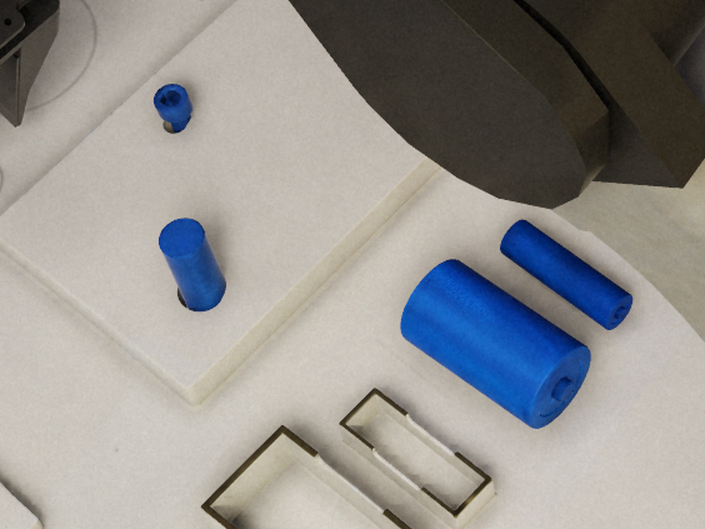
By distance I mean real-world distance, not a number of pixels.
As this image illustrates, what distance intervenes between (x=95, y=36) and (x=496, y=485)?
250mm

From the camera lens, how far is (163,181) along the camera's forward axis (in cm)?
86.6

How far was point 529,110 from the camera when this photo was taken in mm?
454

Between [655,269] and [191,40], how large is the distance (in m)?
0.404

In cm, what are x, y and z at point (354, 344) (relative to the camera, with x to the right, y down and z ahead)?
(0.1, 2.8, 83.5)

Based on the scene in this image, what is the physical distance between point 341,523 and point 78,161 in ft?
0.570

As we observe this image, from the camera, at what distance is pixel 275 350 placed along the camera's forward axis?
0.839m

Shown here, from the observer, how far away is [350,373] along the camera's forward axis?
83.0 centimetres

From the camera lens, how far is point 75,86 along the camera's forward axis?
35.89 inches

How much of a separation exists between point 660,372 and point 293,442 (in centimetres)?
12.7

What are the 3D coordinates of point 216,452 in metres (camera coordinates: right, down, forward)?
(-0.046, 0.064, 0.823)

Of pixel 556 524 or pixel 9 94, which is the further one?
pixel 9 94

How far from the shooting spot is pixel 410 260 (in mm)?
848

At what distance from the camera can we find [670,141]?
46.4cm

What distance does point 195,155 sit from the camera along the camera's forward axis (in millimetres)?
870

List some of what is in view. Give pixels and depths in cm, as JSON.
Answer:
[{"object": "thin blue cylinder", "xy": [580, 288], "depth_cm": 81.6}, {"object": "blue peg", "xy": [201, 277], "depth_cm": 82.0}, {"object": "large blue cylinder", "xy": [464, 342], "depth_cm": 79.5}]
